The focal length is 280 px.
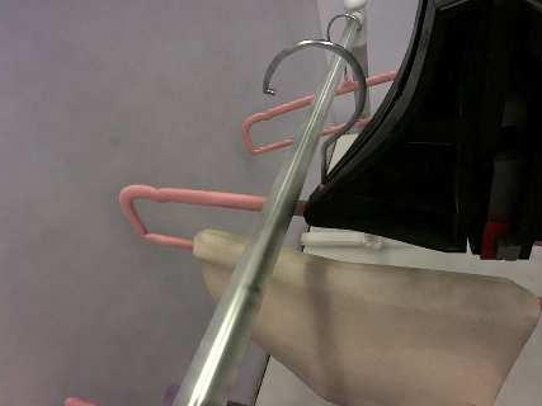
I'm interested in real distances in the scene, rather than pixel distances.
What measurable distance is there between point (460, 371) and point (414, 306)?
61 millimetres

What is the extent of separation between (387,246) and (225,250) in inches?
23.14

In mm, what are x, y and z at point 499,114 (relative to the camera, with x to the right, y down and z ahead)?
(68, -26, 82)

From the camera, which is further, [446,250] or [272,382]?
[272,382]

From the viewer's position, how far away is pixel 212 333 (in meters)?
0.096

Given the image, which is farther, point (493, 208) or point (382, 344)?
point (382, 344)

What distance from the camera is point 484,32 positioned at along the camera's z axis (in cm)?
7.0

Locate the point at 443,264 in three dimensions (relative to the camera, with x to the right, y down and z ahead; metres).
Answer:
(0.391, 0.139, 0.623)

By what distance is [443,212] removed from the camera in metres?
0.115

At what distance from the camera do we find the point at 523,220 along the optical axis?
0.094 metres

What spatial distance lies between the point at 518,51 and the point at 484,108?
0.050 metres

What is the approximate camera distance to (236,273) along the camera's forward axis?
0.367 ft

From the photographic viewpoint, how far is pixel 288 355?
0.250 m

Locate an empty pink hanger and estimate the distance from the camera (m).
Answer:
[286, 108], 0.412 m

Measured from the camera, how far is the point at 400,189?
0.437ft

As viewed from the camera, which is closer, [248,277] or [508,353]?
[248,277]

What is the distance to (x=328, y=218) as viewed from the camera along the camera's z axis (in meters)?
0.164
